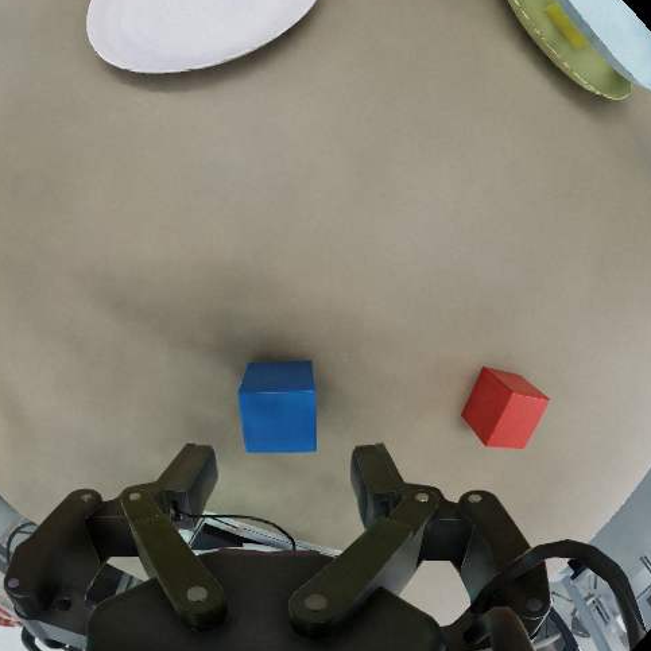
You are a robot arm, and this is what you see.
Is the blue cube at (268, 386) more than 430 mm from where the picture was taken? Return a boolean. False
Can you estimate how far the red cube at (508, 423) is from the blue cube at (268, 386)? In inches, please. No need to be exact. 7 in.
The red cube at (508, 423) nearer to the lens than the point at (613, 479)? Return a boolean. True
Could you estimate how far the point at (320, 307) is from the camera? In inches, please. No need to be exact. 9 in.
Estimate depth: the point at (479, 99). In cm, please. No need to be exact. 19 cm.
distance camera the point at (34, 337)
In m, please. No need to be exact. 0.21 m.
